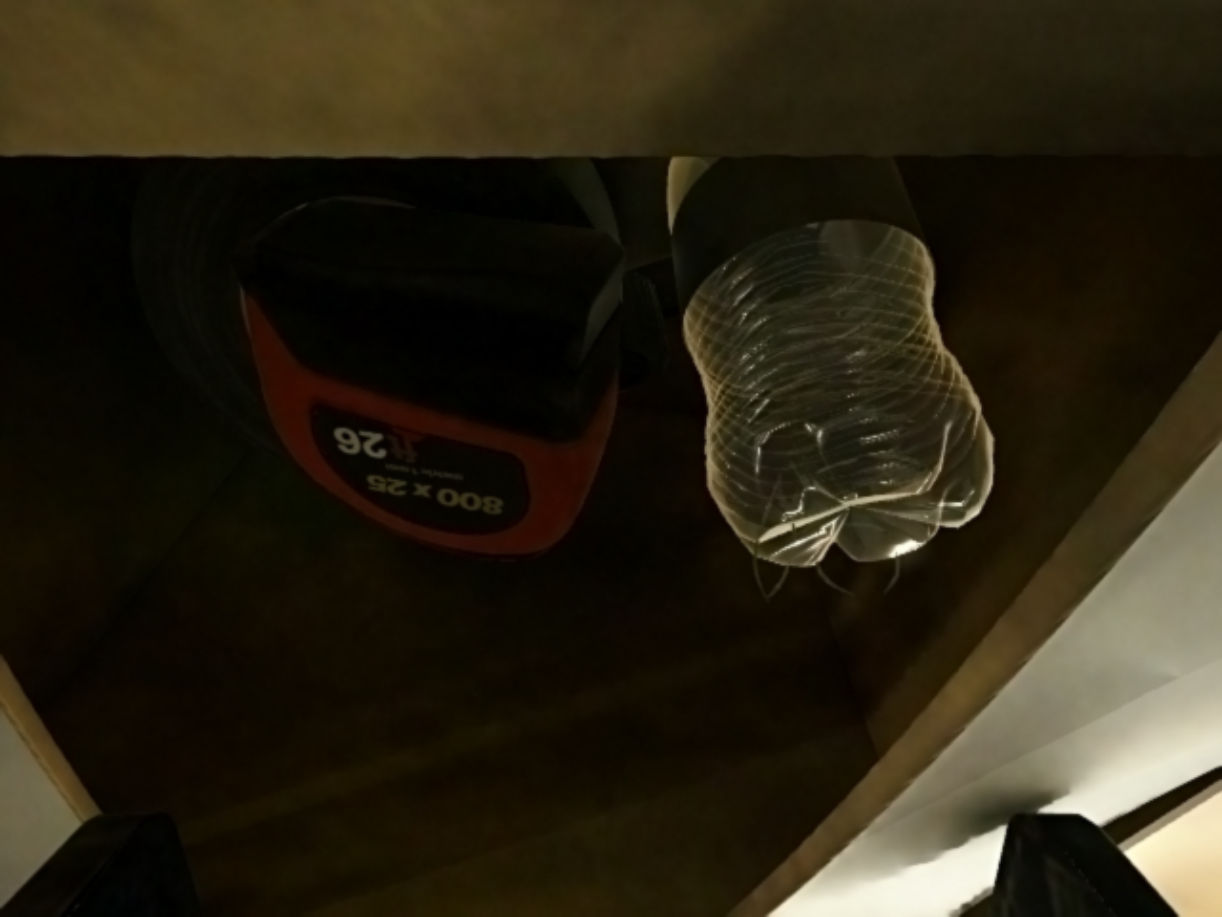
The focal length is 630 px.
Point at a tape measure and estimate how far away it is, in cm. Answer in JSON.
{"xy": [430, 411], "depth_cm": 13.0}
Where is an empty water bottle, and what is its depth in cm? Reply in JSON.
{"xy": [783, 337], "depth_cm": 13.5}
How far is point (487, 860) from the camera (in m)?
0.15
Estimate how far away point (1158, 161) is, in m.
0.11
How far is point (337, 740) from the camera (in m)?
0.17
